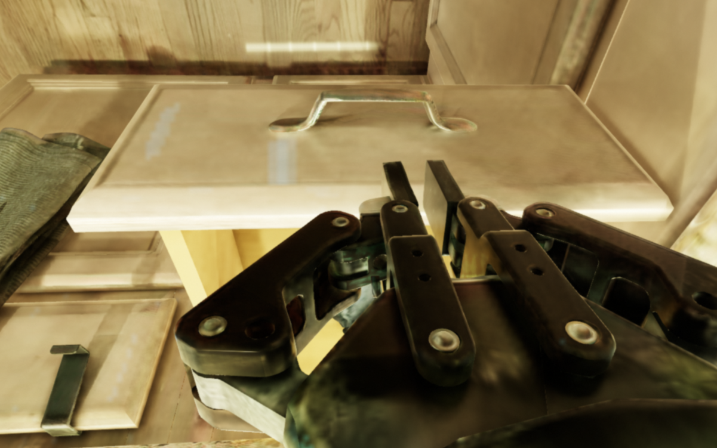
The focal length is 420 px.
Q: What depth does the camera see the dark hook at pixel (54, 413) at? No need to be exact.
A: approx. 0.38 meters
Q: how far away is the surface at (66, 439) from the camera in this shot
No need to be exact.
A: approx. 0.40 meters
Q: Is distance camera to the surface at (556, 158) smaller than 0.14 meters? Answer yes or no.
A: no
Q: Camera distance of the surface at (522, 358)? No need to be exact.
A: approx. 0.08 meters
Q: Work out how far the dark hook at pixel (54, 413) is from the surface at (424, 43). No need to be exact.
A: approx. 0.97 meters
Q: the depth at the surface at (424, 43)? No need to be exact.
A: approx. 1.01 meters
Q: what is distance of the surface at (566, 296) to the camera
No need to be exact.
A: approx. 0.08 meters
